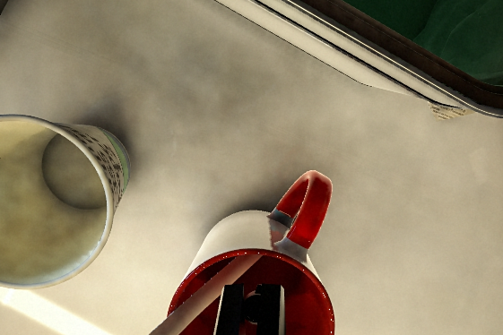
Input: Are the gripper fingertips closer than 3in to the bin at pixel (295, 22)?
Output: no
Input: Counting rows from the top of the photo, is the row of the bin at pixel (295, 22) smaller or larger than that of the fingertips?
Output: The row number is smaller for the bin at pixel (295, 22).
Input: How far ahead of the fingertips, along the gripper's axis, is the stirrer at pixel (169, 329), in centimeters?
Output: 9.1cm from the fingertips.
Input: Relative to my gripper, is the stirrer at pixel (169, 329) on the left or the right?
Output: From what I can see, left.
